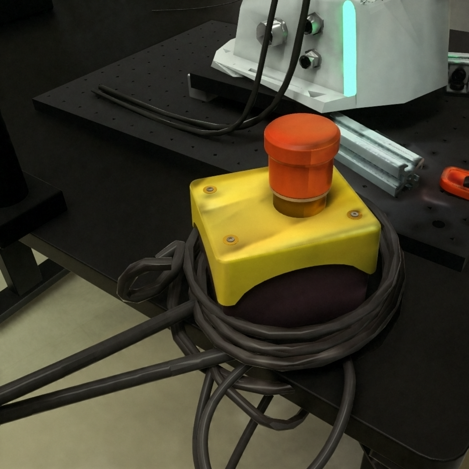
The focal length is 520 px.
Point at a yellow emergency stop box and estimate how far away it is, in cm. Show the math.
Position in the image: (250, 226)
Opposite edges: (199, 244), (363, 202)
Size in pixels = √((363 − 199)² + (244 − 202)²) = 169 px
True size ≈ 9.5 cm
Depth = focal length × true size / size in pixels = 520 × 9.5 / 169 = 29.2 cm
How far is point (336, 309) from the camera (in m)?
0.309
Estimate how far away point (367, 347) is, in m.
0.295
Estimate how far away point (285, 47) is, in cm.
45.8
